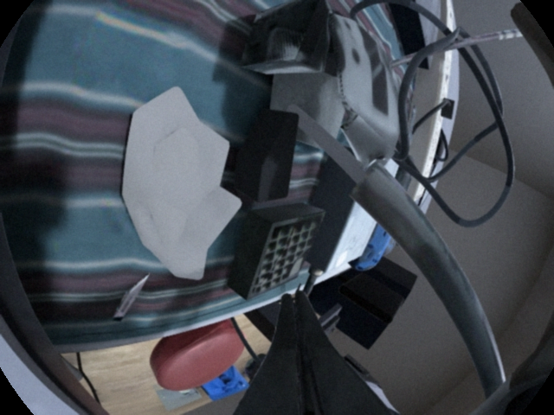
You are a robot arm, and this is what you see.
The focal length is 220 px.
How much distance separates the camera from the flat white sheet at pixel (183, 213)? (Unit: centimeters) 9.4 cm
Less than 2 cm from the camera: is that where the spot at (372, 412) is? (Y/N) N
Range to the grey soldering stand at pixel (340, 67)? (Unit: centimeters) 6.5 cm
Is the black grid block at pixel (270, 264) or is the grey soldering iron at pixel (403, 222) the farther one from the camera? the black grid block
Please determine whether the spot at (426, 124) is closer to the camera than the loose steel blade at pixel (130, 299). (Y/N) N
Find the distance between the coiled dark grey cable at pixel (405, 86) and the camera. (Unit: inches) 3.3 in
